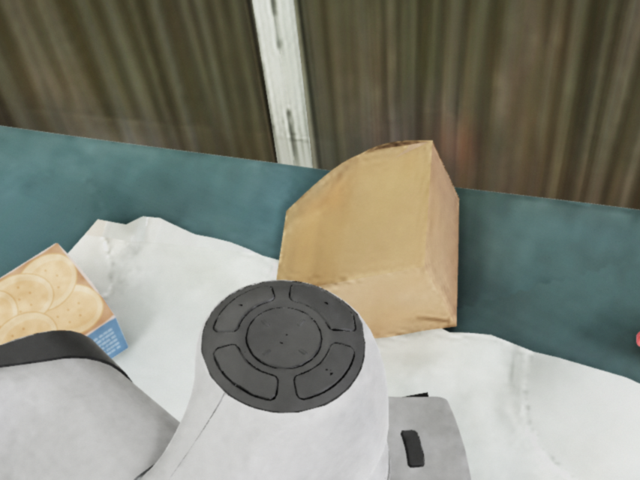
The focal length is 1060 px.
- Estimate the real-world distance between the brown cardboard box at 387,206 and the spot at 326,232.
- 53 mm
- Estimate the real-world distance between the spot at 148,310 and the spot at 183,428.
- 428 mm
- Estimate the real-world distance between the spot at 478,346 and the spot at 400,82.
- 445 mm
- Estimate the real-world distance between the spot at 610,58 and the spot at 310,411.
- 777 mm
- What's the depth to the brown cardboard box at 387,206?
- 837 mm
